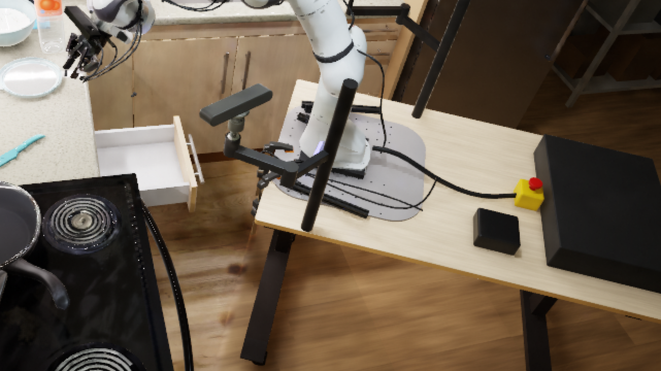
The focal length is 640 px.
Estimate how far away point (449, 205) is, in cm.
193.1
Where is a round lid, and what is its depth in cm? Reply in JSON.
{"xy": [28, 76], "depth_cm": 200.0}
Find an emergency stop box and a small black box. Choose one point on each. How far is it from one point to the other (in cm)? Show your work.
Emergency stop box: pixel (534, 198), depth ≈ 191.9 cm
Small black box: pixel (496, 235), depth ≈ 180.0 cm
Offset across the image ≈ 18.4 cm
Depth offset = 191.9 − 180.0 = 11.9 cm
Distance = √(offset across the image² + depth offset²) = √(18.4² + 11.9²) = 21.9 cm
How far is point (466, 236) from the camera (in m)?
1.853
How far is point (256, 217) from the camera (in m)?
1.805
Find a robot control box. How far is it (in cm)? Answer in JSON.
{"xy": [581, 179], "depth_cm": 194.8}
